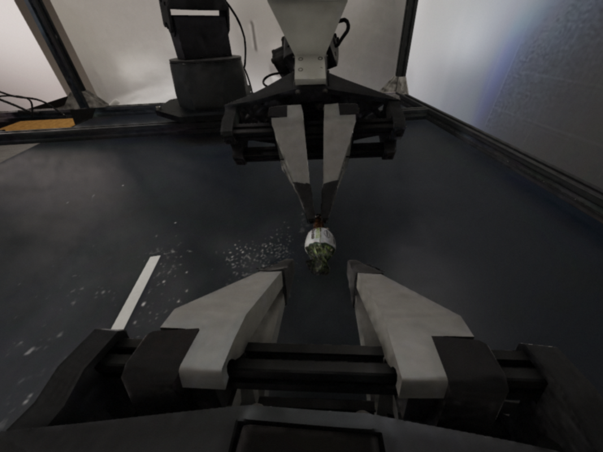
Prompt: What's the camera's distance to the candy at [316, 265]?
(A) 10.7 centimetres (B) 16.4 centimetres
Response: (B)

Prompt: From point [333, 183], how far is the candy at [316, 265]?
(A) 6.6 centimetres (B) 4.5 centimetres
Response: (A)

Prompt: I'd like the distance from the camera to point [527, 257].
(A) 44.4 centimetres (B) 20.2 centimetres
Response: (B)

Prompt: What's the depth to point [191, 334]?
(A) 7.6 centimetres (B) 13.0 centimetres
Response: (A)

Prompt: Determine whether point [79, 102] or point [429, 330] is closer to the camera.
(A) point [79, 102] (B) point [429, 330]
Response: (B)

